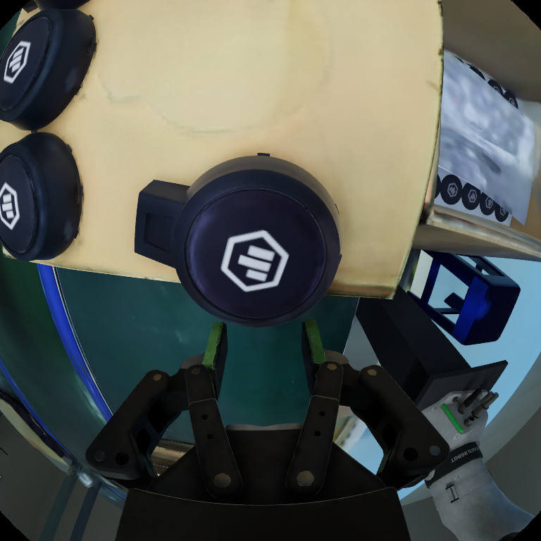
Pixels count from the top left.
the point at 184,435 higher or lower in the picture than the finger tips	lower
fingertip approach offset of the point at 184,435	11.0cm
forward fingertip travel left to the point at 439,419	5.6cm
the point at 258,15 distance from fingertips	19.3cm
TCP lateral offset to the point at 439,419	31.5cm to the right
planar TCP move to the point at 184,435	16.2cm to the left, 35.8cm down
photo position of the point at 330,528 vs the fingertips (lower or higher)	lower
